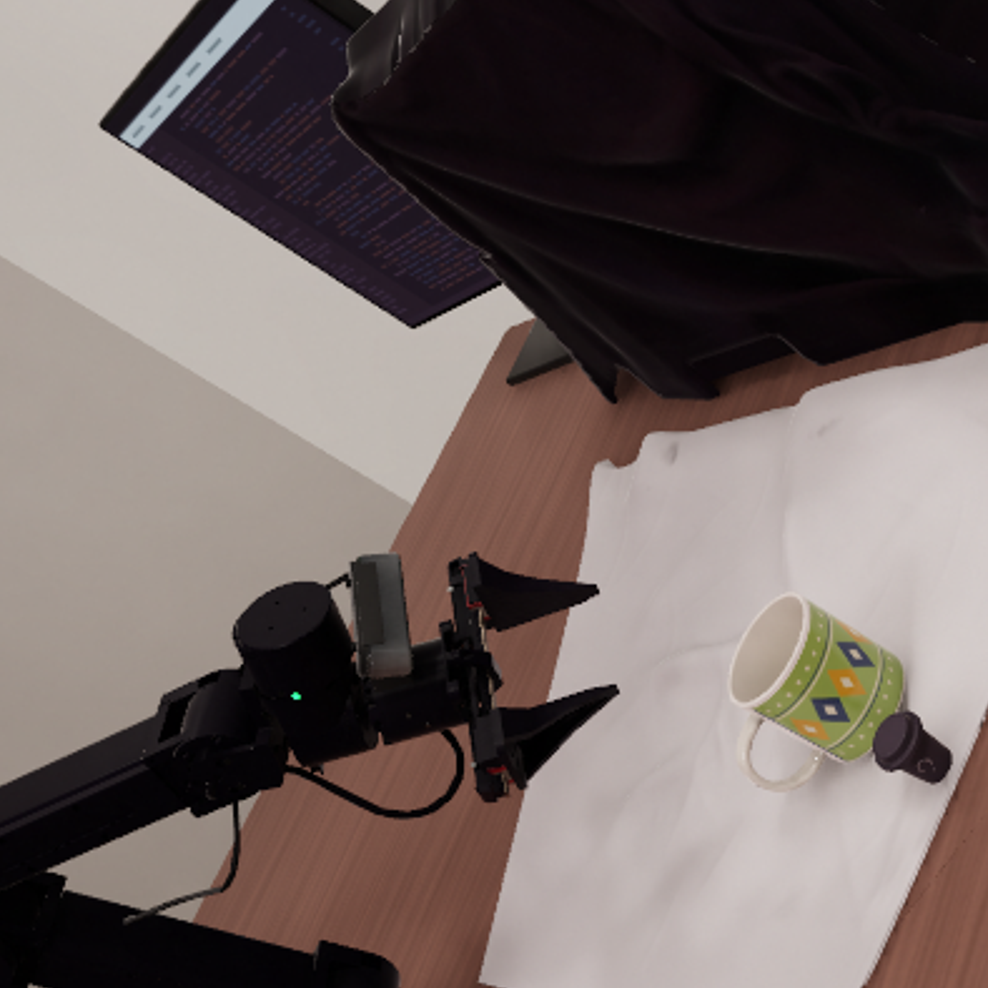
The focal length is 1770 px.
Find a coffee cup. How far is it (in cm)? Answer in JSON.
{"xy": [811, 663], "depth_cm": 108.7}
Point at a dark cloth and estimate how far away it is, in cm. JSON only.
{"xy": [665, 189], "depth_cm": 139.3}
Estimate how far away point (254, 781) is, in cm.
111.2
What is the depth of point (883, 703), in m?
1.105
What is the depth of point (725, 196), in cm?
135.9
